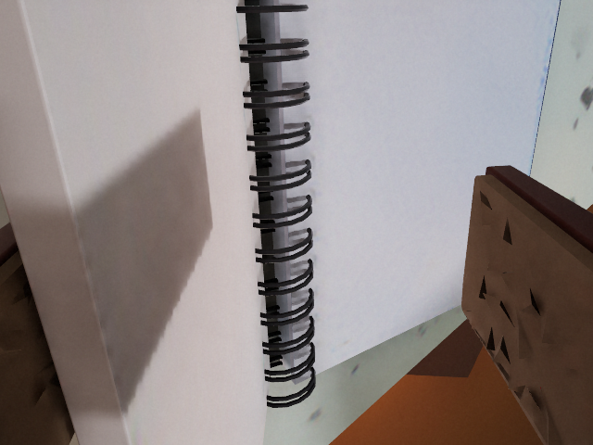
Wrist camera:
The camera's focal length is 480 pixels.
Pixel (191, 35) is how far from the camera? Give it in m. Approx. 0.084 meters.
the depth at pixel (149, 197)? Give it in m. Approx. 0.062 meters.
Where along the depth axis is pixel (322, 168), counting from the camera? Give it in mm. Approx. 173 millimeters.
